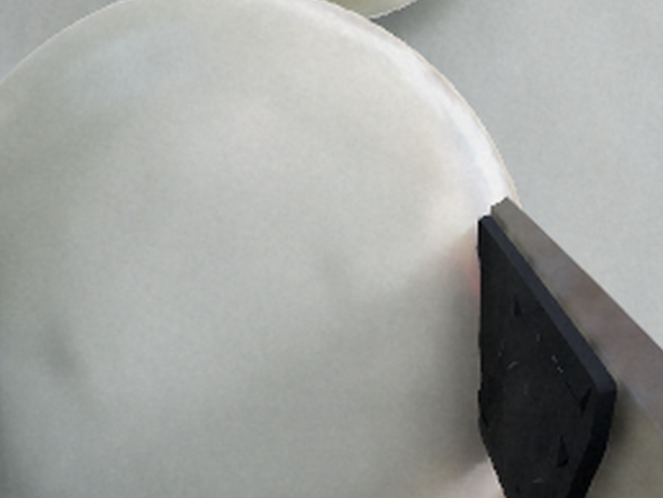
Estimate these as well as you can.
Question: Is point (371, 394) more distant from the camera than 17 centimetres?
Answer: Nope.

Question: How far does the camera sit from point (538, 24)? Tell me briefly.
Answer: By my estimate, point (538, 24) is 16.9 centimetres from the camera.

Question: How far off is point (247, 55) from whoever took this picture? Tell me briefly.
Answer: The camera sees point (247, 55) at a depth of 7.9 centimetres.

